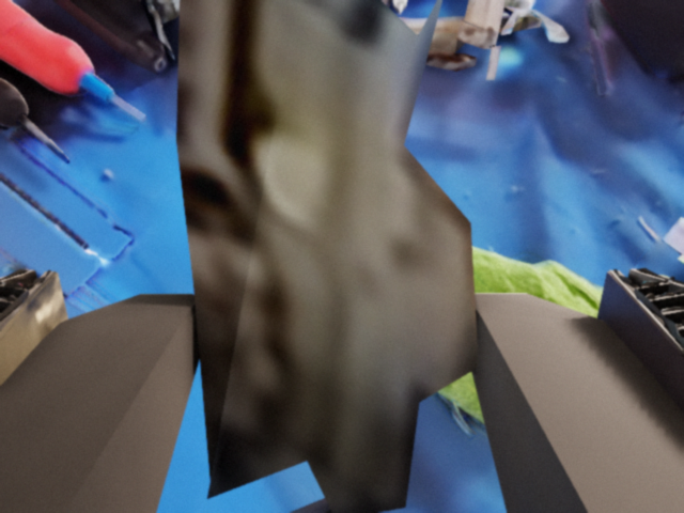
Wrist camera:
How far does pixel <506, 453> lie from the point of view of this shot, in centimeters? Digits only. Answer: 7.1
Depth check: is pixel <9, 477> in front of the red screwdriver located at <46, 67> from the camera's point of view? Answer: yep
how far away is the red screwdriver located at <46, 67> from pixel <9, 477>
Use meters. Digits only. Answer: 0.285
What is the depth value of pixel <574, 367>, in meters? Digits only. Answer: 0.070
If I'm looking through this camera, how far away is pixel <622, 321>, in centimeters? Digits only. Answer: 7.6
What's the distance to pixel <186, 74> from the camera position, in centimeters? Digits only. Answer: 8.5
